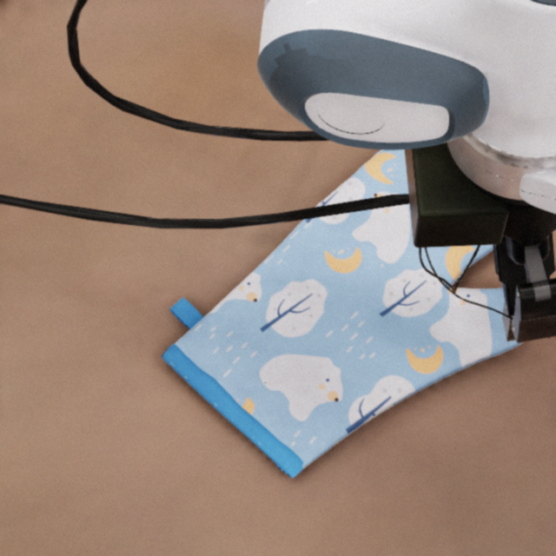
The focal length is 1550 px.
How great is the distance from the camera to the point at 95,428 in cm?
107.5

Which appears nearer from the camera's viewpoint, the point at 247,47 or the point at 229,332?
the point at 229,332

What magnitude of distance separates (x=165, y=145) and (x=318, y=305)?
0.183 meters

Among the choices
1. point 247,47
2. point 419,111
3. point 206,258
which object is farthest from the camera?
point 247,47

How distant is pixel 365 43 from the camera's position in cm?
71.2

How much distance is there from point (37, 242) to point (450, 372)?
0.318 m

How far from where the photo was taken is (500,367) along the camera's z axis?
1.070 metres

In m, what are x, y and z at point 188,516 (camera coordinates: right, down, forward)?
(-0.060, 0.160, 1.043)

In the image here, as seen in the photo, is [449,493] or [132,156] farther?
[132,156]

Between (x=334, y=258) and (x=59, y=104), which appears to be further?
(x=59, y=104)

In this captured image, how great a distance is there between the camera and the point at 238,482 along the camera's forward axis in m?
1.050

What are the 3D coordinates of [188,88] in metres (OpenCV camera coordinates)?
(-0.068, -0.145, 1.187)

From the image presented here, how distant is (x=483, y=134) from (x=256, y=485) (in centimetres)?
35.9

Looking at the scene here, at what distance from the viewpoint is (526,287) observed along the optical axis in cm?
88.9

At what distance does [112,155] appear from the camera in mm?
1167

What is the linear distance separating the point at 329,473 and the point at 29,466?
0.679 ft

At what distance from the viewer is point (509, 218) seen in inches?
33.98

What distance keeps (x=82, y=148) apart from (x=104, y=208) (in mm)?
55

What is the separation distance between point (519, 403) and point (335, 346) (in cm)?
13.1

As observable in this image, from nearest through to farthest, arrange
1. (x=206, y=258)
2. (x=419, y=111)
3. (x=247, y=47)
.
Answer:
(x=419, y=111), (x=206, y=258), (x=247, y=47)

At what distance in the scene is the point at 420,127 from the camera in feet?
2.444

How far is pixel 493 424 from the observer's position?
105.3 cm

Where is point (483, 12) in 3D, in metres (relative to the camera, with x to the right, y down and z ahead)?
(0.091, -0.118, 0.689)
